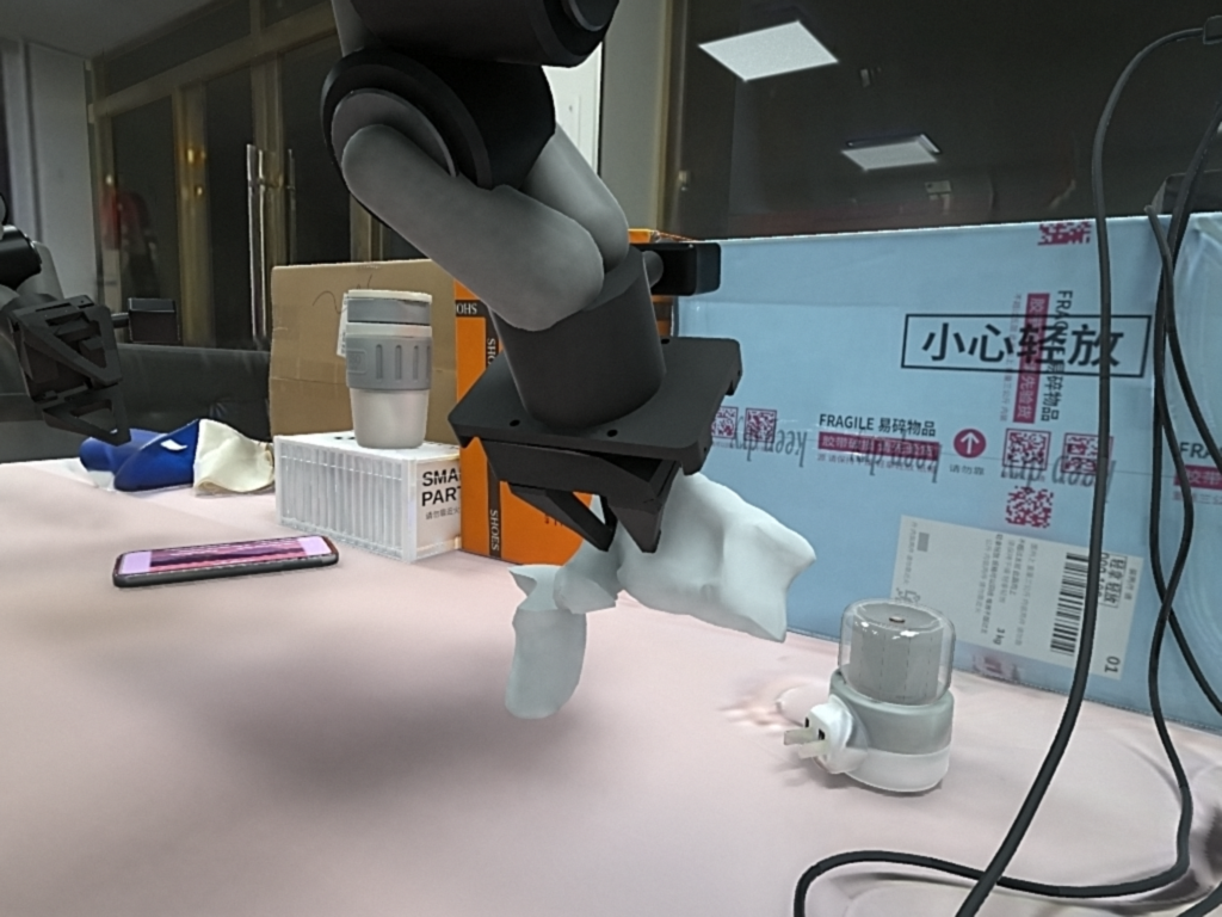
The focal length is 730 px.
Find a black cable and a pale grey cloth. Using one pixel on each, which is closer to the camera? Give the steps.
Black cable: at (1062, 891), depth: about 26.8 cm
Pale grey cloth: at (709, 551), depth: about 31.1 cm
Compare the depths: 26.8 < 31.1
Closer: black cable
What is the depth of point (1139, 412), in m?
0.40
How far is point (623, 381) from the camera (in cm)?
25.3
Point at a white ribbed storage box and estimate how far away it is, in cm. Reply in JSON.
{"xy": [334, 497], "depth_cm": 71.0}
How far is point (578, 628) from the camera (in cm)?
35.6
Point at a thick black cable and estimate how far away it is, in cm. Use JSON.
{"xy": [986, 882], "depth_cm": 22.6}
